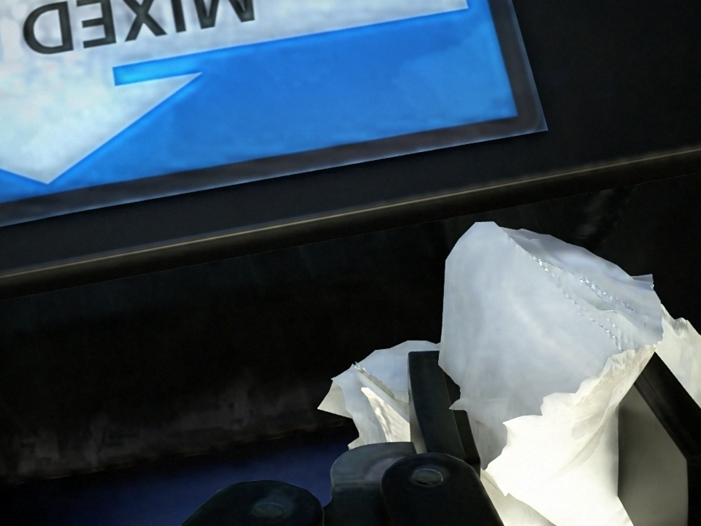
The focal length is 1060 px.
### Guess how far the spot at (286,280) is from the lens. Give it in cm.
The spot at (286,280) is at a depth of 73.0 cm.

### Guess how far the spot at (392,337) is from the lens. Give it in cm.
The spot at (392,337) is at a depth of 72.1 cm.

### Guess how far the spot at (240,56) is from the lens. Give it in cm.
The spot at (240,56) is at a depth of 32.3 cm.

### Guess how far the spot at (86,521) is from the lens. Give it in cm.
The spot at (86,521) is at a depth of 87.3 cm.

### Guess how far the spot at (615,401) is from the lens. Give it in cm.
The spot at (615,401) is at a depth of 14.8 cm.

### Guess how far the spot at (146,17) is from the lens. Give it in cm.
The spot at (146,17) is at a depth of 32.9 cm.

